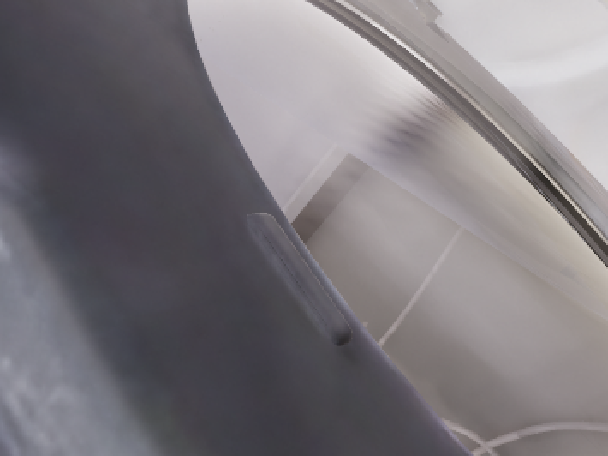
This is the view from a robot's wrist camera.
Work out how far the point at (292,393) is from the camera's viewpoint. [mm] Return JSON.
Answer: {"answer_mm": 109}
Estimate the distance between the camera and the point at (315,264). [mm] Return JSON.
Answer: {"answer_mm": 141}
Depth of the point at (225,357) from the viewer (mm)? Return JSON.
Answer: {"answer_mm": 103}
I wonder if the point at (228,417) is further away from the camera than the point at (399,393). Return JSON.
Answer: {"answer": false}
At what distance from the camera does the point at (156,247) appear (mm)? Return JSON.
Answer: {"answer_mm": 110}
